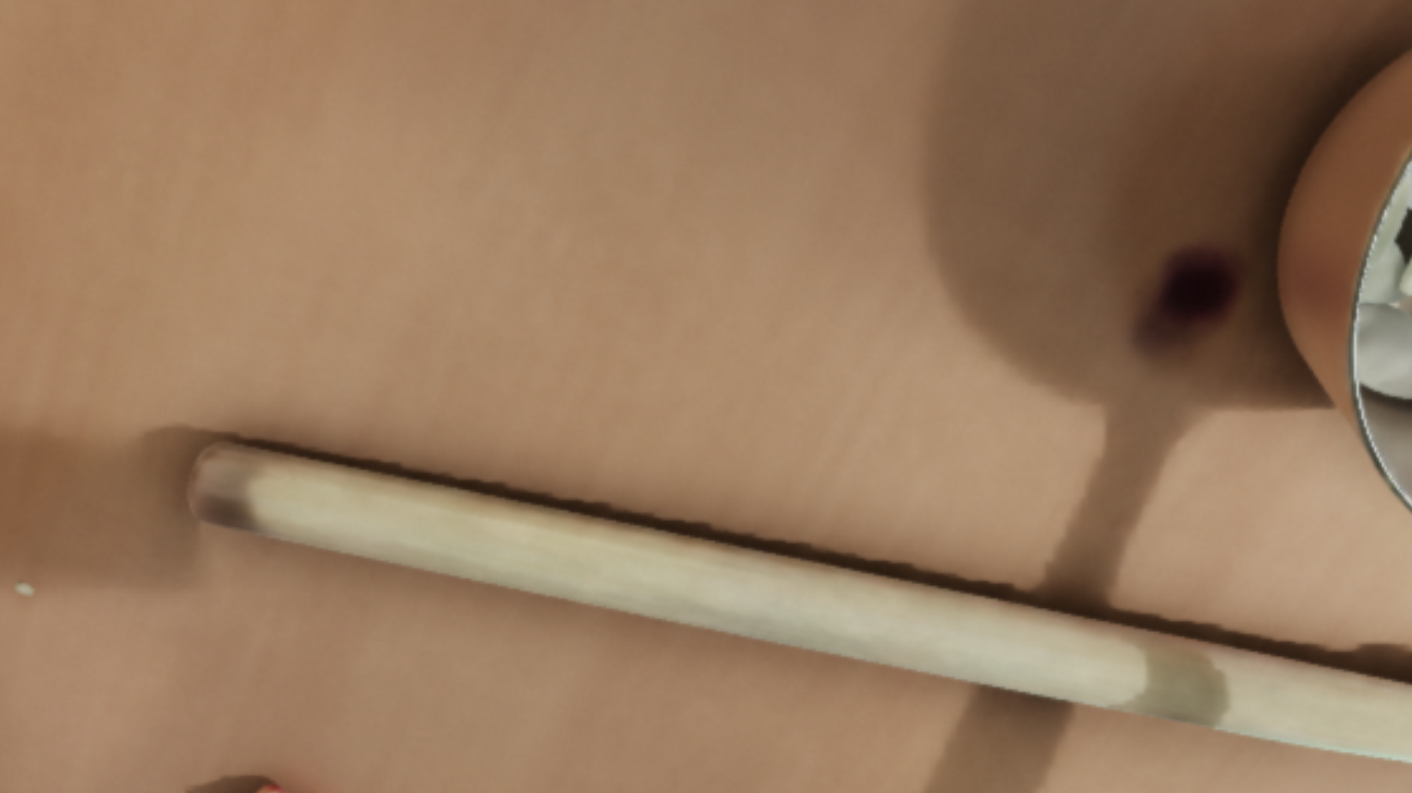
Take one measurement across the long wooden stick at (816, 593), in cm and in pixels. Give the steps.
Physical size ≈ 1.2 cm
Edges: (806, 648), (823, 563)
Size in pixels = √((823 - 806)² + (648 - 563)²) = 87 px
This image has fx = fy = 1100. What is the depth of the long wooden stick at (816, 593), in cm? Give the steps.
Distance = focal length × physical size / size in pixels = 1100 × 1.2 / 87 = 15.2 cm
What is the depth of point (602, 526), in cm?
15.5
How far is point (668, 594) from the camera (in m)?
0.154
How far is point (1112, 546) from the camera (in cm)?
16.4
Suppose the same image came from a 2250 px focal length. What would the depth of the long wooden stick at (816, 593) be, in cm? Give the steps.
Distance = focal length × physical size / size in pixels = 2250 × 1.2 / 87 = 31.0 cm
